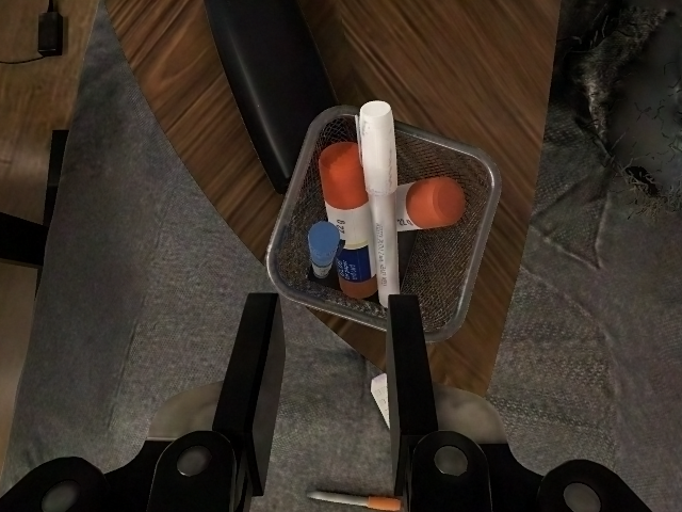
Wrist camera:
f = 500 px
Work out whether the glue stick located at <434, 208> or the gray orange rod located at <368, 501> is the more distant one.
In this photo, of the glue stick located at <434, 208> and the gray orange rod located at <368, 501>, the more distant one is the gray orange rod.
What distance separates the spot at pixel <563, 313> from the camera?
The depth of the spot at pixel <563, 313> is 31.3 inches.
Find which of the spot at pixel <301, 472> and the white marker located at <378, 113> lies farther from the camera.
Ranking the spot at pixel <301, 472> and the white marker located at <378, 113> by depth, the farther comes out as the spot at pixel <301, 472>.
